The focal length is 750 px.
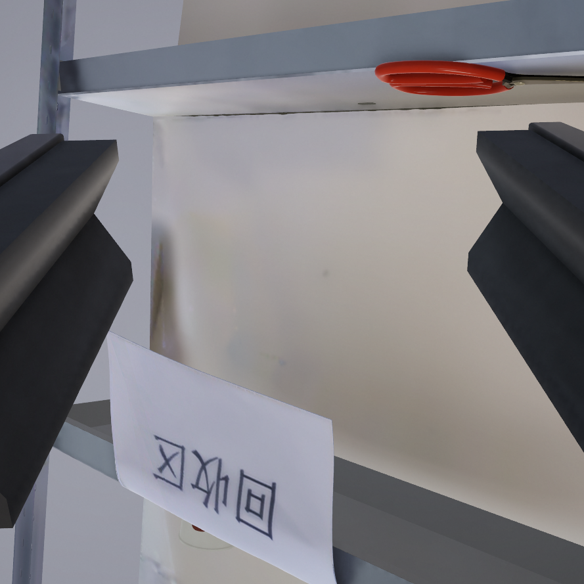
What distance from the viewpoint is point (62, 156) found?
0.095 m

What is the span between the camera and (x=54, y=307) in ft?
0.275

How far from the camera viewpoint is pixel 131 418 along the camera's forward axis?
0.725 meters

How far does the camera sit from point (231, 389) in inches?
24.11

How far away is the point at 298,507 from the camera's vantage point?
57.9 cm

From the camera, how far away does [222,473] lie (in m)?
0.643

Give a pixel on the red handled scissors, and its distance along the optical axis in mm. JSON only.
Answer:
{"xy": [424, 77], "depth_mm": 541}

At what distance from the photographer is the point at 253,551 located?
62.6 centimetres

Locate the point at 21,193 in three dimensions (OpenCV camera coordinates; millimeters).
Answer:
(-28, -10, 79)

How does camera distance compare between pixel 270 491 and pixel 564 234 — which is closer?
pixel 564 234

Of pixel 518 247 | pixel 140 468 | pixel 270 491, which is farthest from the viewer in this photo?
pixel 140 468

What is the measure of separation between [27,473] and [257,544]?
0.587 metres

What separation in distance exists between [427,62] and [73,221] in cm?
45.5

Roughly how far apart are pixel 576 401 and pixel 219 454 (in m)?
0.592

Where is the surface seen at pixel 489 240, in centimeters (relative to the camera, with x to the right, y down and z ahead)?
(2.8, -0.7, 10.7)

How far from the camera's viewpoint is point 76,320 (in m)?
0.087

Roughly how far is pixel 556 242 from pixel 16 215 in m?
0.056

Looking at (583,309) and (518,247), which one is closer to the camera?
(583,309)
